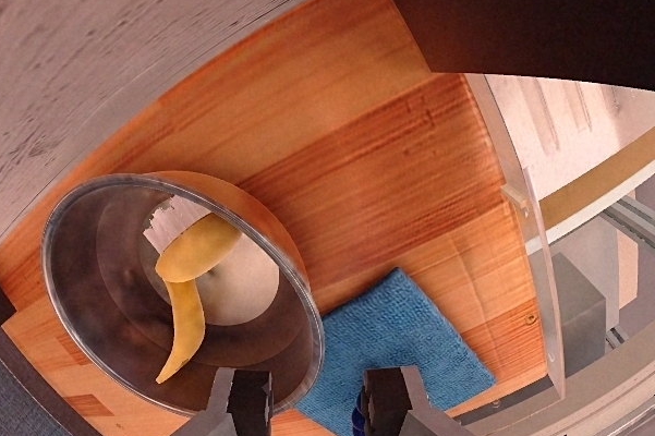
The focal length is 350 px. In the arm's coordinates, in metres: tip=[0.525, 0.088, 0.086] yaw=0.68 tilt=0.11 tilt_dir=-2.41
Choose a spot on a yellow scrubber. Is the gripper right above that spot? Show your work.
Yellow scrubber: at (194, 245)
Where the gripper would land: (320, 350)
Error right in the picture: about -0.042 m
Error up in the picture: about 0.031 m
Picture right, in the arm's axes = (cos(yaw), sin(yaw)) = (cos(0.68), sin(0.68)) = (0.778, 0.629)
Picture up, in the arm's axes = (-sin(yaw), cos(yaw)) = (-0.629, 0.778)
Move = error right * picture right + error up * picture up = -0.042 * (0.778, 0.629) + 0.031 * (-0.629, 0.778) = (-0.052, -0.002) m
Target = tip + move = (0.525, 0.088) + (-0.052, -0.002) = (0.473, 0.086) m
Distance to move = sqrt((-0.052)^2 + (-0.002)^2) = 0.052 m
Lined up (within 0.02 m)? 0.052 >= 0.02, so no
